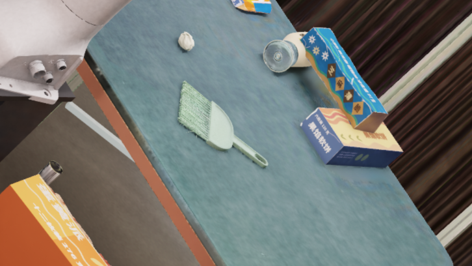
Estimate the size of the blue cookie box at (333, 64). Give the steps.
Real size ≈ 21.7 cm
Opposite edges: (310, 30), (376, 129)
Apparent size = √((376 − 310)² + (129 − 30)²) = 119 px
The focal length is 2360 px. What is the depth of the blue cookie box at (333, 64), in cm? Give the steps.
Depth = focal length × real size / apparent size = 2360 × 21.7 / 119 = 430.4 cm
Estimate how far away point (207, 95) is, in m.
3.981
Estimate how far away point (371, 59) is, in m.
4.899
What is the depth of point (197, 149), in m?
3.830
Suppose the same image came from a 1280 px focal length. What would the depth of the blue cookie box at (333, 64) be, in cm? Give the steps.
Depth = focal length × real size / apparent size = 1280 × 21.7 / 119 = 233.4 cm
